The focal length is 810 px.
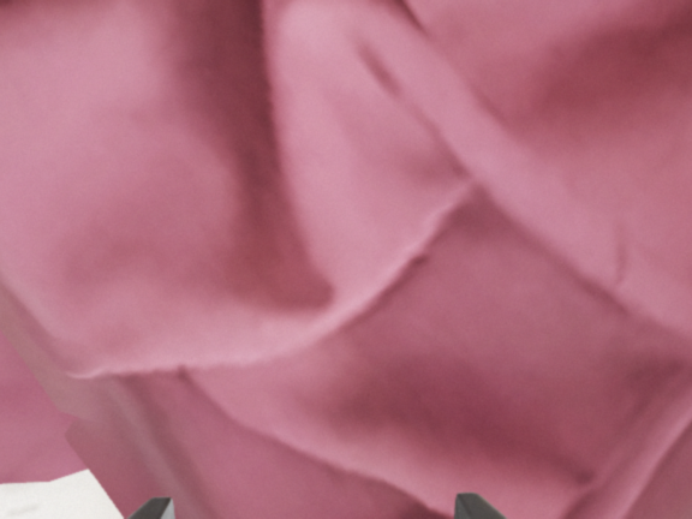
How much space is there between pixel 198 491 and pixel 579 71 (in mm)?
106

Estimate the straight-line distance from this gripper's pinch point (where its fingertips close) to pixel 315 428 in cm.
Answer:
3.3

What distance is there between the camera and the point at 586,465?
15.0 centimetres

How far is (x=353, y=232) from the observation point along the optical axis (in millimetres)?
140

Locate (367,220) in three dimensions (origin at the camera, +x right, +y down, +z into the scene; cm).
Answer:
(0.4, -0.7, 14.1)

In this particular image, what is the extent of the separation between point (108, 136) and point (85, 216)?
0.01m

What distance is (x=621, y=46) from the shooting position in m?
0.15

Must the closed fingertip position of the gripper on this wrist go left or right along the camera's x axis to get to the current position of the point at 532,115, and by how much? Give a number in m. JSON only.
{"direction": "right", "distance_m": 0.038}

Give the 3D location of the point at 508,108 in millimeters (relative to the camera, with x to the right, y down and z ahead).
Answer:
(29, -27, 146)

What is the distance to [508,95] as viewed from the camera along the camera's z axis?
0.15 meters

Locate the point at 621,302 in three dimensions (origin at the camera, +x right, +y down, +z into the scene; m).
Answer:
(0.050, 0.008, 0.149)

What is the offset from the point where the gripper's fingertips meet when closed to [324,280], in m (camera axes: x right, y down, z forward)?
(0.001, -0.034, 0.028)

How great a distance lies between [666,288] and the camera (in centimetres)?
15.1

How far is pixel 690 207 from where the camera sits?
152 millimetres

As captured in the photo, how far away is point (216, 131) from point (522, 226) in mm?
56

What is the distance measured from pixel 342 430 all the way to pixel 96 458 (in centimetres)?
5.6

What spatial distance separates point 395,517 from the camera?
0.479 ft

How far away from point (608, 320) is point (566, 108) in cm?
3.9

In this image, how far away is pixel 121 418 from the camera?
161 millimetres

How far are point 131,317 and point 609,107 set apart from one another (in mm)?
96

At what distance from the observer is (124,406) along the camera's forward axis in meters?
0.16
